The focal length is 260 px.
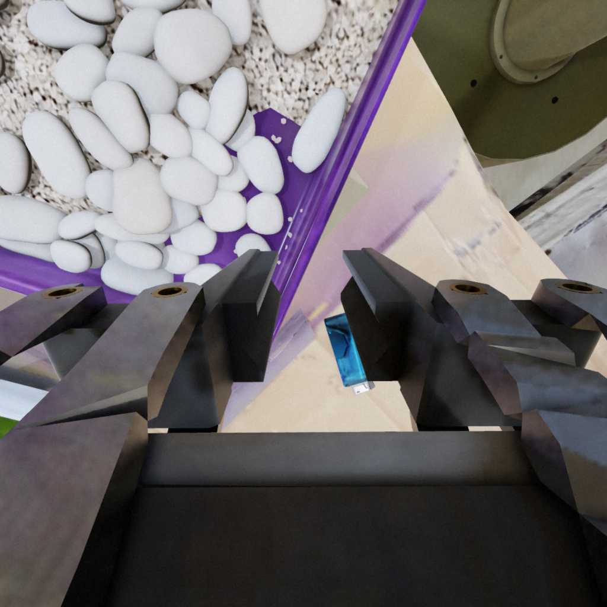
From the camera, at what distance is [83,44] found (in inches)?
5.11

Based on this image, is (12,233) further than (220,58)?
Yes

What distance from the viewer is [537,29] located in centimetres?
45.3

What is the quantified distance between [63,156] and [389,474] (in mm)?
206

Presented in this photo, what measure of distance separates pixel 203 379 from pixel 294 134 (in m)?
0.176

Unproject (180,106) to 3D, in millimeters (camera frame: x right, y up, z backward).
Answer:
(-69, 110, -146)

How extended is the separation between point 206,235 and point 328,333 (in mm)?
119

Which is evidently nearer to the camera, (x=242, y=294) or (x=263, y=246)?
(x=242, y=294)

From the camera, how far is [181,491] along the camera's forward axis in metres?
0.020

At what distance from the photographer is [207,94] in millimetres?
153

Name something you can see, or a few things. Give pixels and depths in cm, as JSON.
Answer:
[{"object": "pebble", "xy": [137, 204], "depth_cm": 15.4}]

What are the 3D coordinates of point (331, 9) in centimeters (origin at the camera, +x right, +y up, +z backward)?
(1.5, 15.3, -13.6)

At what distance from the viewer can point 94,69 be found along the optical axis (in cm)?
13.2

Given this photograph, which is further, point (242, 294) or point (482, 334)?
point (242, 294)

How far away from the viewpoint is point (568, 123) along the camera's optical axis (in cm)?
57.8

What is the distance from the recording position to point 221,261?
0.653 ft

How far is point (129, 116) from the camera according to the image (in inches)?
5.33

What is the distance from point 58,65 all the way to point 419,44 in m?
0.656
